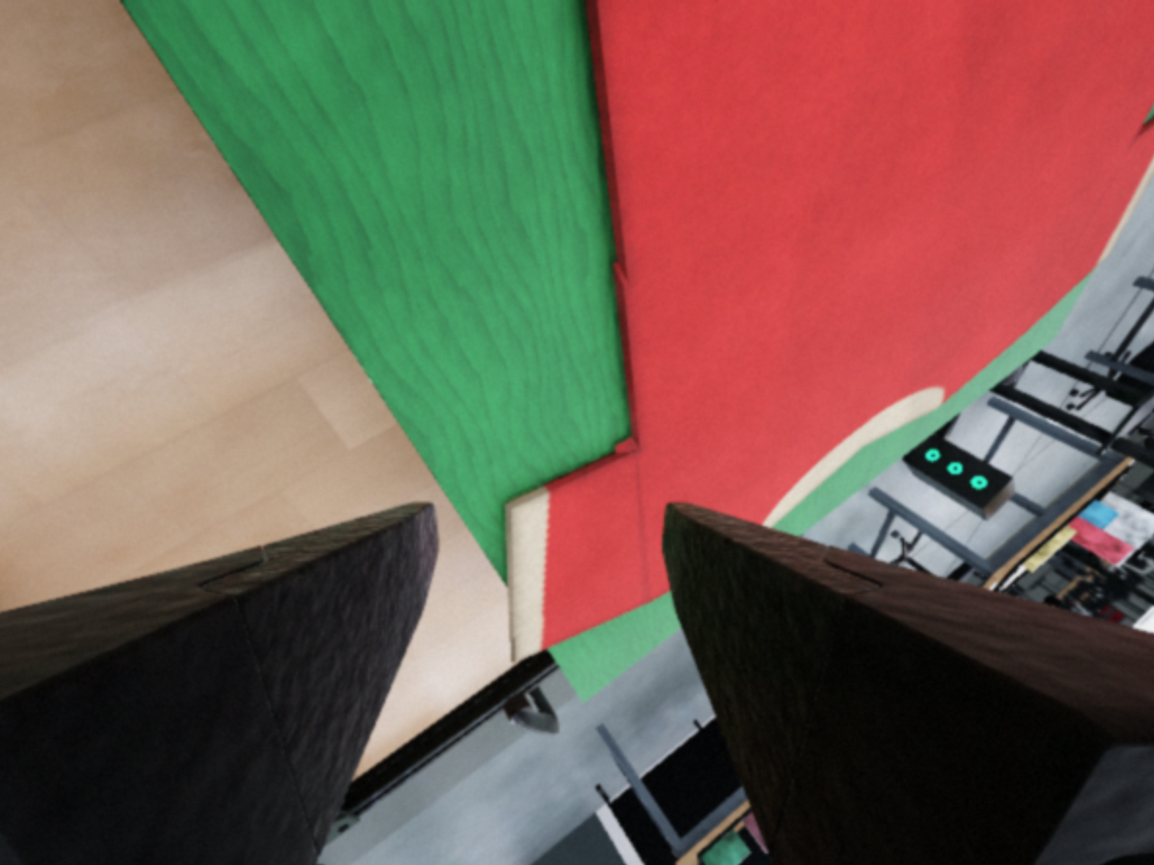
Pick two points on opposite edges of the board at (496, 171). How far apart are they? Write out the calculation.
Actual span ≈ 7.2 cm
Endpoints: (313, 293), (598, 105)
Apparent span = √((598 − 313)² + (293 − 105)²) = 341 px
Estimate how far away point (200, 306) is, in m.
0.189
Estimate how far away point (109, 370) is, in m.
0.186
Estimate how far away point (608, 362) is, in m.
0.165
